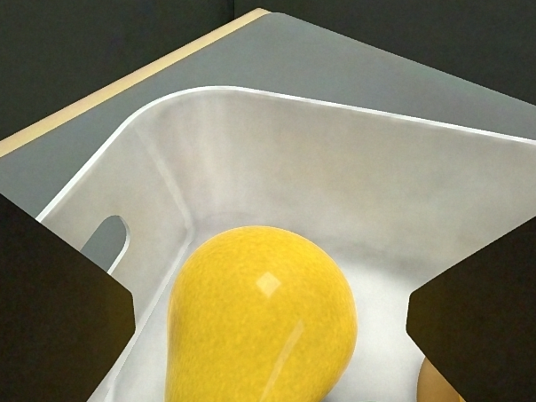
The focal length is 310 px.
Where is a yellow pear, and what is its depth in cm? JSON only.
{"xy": [243, 371], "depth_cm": 8.8}
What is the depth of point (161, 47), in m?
0.66
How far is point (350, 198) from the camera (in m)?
0.16
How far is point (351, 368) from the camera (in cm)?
15.5
